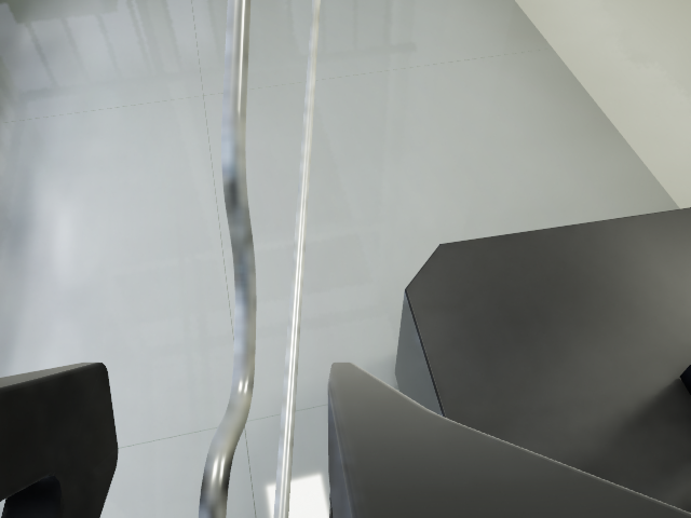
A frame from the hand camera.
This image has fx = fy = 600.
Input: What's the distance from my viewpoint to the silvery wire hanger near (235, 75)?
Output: Roughly 2.6 in.
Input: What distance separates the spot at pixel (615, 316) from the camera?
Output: That's 27.5 in.
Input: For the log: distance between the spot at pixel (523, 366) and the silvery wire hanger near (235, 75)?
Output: That's roughly 25.3 in.
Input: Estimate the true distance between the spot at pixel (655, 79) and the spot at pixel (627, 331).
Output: Estimated: 37.5 in.
